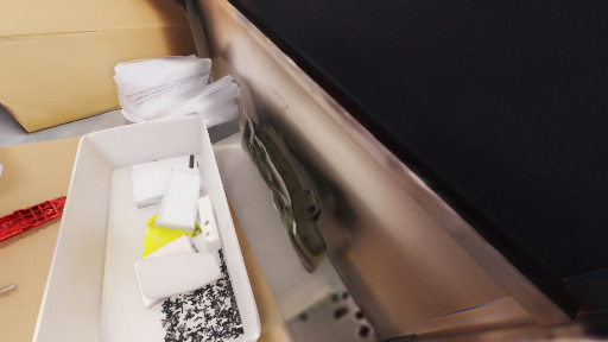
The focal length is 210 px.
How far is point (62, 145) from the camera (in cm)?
41.5
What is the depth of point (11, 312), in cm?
25.4
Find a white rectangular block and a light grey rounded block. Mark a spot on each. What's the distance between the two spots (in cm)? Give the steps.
White rectangular block: pixel (144, 182), depth ~ 37.5 cm
Light grey rounded block: pixel (187, 278), depth ~ 28.2 cm
Difference across the image ~ 17.5 cm
Depth difference = 37.5 - 28.2 = 9.3 cm
Distance = sqrt(difference across the image**2 + depth difference**2) = sqrt(17.5**2 + 9.3**2) = 19.8 cm
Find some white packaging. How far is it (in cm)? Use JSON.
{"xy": [130, 86], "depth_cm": 46.3}
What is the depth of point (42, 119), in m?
0.428
